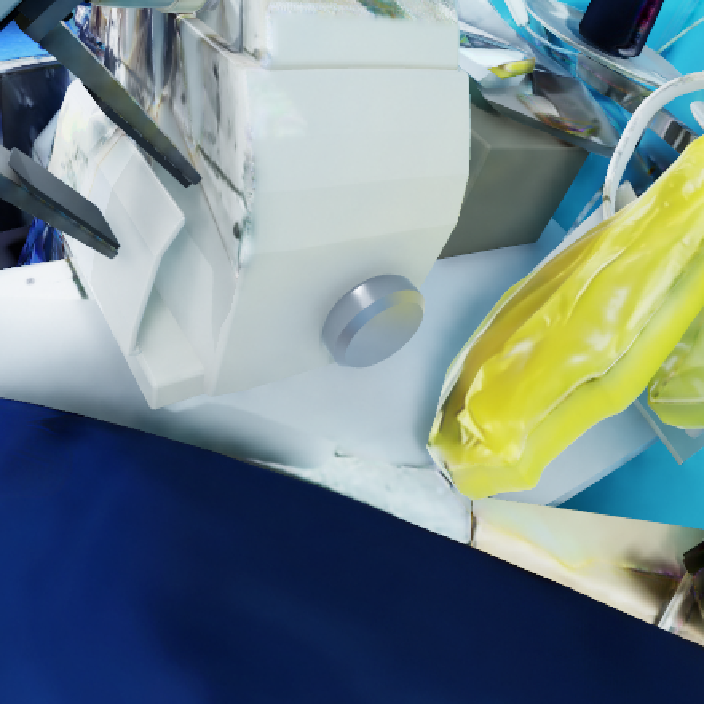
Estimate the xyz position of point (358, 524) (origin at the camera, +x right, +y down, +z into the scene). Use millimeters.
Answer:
(3, 64, 233)

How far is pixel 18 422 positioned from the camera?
215 millimetres

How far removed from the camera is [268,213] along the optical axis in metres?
0.232

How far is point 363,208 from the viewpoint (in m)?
0.258

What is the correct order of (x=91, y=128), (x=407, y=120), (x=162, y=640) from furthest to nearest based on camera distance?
1. (x=91, y=128)
2. (x=407, y=120)
3. (x=162, y=640)

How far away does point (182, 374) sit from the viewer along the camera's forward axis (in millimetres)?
289

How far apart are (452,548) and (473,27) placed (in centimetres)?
41.2

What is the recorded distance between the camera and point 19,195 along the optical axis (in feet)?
0.614

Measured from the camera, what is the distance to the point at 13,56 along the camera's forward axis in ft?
1.011

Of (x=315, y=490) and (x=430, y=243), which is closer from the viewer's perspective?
(x=315, y=490)

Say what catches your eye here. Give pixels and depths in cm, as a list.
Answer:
- sewing machine handwheel (361, 318): 28.0 cm
- dark thread cone (634, 2): 32.9 cm
- navy fabric (120, 680): 15.5 cm

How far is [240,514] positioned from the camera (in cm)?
21.2

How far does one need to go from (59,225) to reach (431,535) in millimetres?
184

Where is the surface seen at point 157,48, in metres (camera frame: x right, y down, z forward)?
(-0.079, -0.136, 0.250)

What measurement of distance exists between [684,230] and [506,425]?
0.387 ft

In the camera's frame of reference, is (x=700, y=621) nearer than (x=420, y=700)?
No

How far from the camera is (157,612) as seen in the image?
174 millimetres

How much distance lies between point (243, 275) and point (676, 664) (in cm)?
26.6
